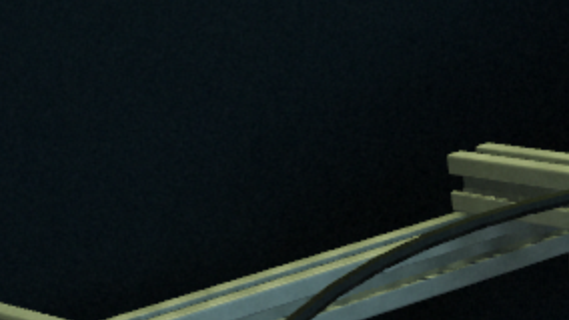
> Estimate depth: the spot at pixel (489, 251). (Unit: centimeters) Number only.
91.9
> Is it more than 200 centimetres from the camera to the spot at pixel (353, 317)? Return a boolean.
false
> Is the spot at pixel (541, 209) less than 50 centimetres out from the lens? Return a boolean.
false
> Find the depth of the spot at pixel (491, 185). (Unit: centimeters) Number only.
91.6
